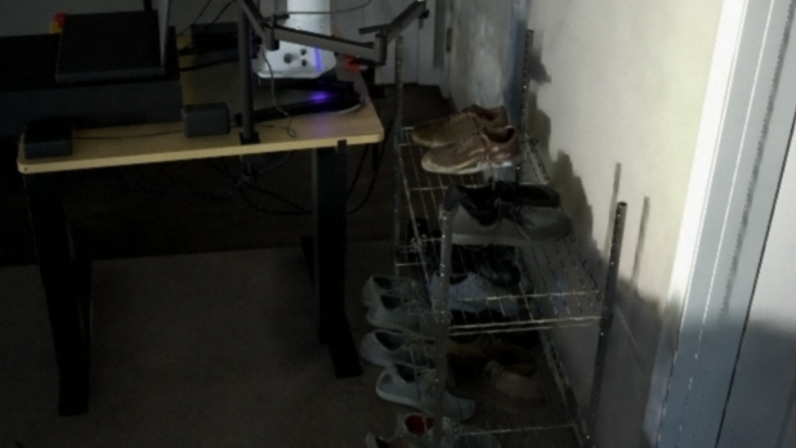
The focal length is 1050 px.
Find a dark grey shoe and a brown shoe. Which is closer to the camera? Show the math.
Dark grey shoe: pixel (493, 224), depth ≈ 257.0 cm
Brown shoe: pixel (481, 143), depth ≈ 289.1 cm
Comparison: 257.0 < 289.1
Closer: dark grey shoe
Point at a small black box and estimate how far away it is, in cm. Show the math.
Position in the image: (44, 138)
Opposite edges: (23, 141), (74, 137)
Apparent size = √((74 − 23)² + (141 − 137)²) = 51 px
Physical size ≈ 11.3 cm
Depth = focal length × physical size / apparent size = 1050 × 11.3 / 51 = 232.6 cm
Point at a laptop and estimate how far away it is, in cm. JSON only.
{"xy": [95, 58], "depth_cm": 257.2}
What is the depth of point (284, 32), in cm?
213.6
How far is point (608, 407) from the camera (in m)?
2.616
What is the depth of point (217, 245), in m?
3.589
